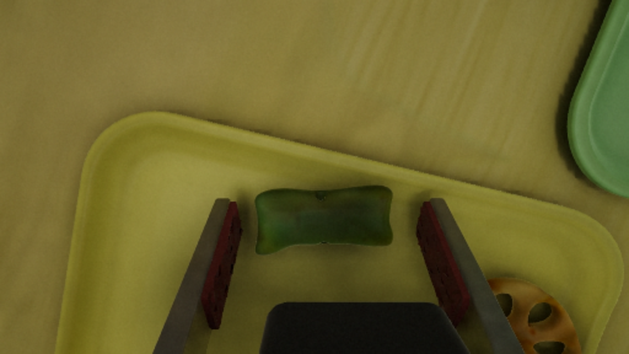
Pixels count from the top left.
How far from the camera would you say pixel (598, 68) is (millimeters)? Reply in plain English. The estimated depth of pixel (598, 68) from the camera is 125 mm.
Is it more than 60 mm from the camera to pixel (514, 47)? yes
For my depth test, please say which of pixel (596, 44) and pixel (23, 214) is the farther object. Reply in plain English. Checking pixel (596, 44) against pixel (23, 214), the farther from the camera turns out to be pixel (23, 214).
